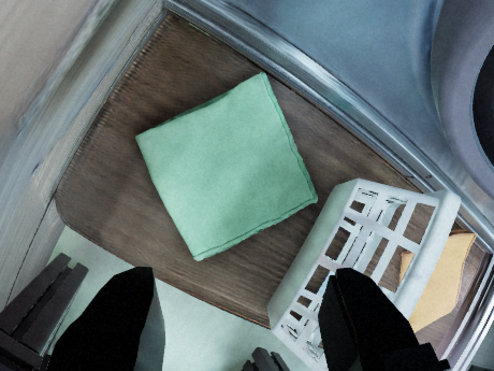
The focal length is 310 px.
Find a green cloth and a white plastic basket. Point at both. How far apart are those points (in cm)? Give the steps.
Green cloth: at (203, 184), depth ≈ 21.2 cm
White plastic basket: at (330, 218), depth ≈ 19.3 cm
Offset across the image ≈ 8.5 cm
Depth offset = 21.2 − 19.3 = 1.9 cm
Total distance = √(offset across the image² + depth offset²) = √(8.5² + 1.9²) = 8.7 cm
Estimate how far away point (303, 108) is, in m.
0.23
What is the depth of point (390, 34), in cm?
12.8
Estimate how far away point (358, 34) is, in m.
0.14
